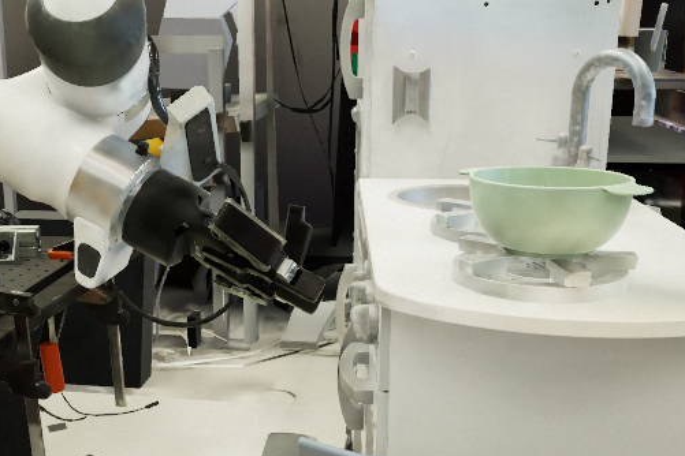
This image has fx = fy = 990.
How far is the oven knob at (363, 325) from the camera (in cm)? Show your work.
Physical size ~ 3.3 cm
Edges: (363, 304), (363, 343)
Apparent size = 343 - 304 = 39 px
Distance = focal length * physical size / apparent size = 990 * 3.3 / 39 = 83.8 cm
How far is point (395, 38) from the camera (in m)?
1.186
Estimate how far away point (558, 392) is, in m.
0.766
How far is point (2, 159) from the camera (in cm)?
85.4
